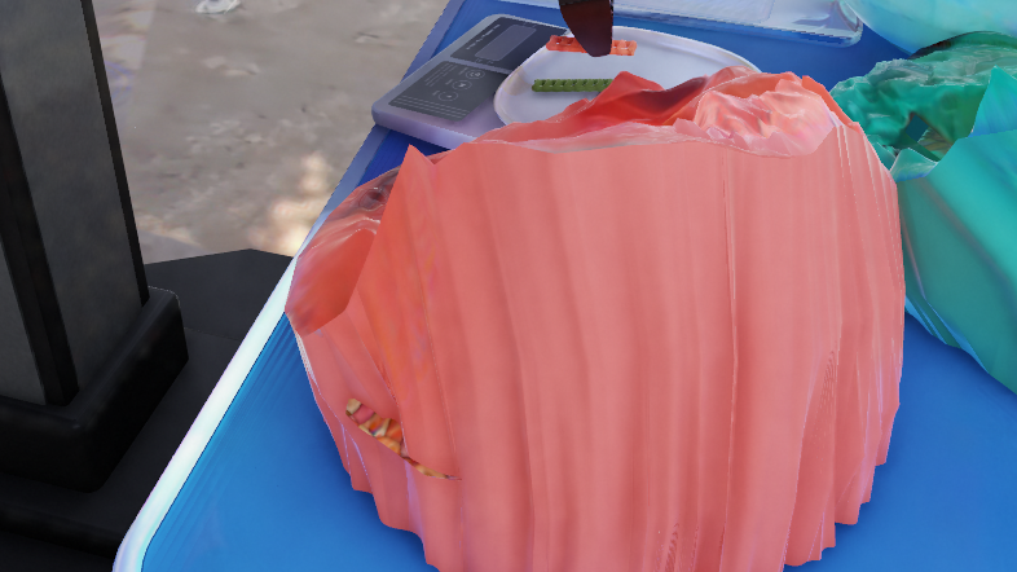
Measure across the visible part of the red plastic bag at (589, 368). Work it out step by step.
Real size ≈ 26.0 cm
Edge pixels: (340, 456), (903, 259)
Apparent size = √((903 - 340)² + (456 - 259)²) = 596 px
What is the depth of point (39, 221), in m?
0.892
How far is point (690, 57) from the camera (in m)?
0.799
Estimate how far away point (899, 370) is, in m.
0.566
